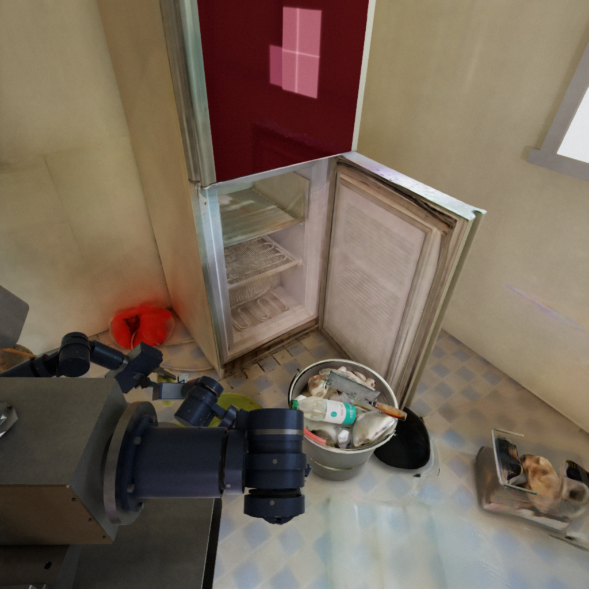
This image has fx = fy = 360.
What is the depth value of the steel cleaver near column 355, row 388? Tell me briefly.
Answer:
Around 113.5 centimeters.
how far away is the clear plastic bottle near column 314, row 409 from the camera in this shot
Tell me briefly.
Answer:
Depth: 104.7 centimeters.
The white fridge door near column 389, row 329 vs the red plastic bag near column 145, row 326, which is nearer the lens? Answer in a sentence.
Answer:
That would be the white fridge door.
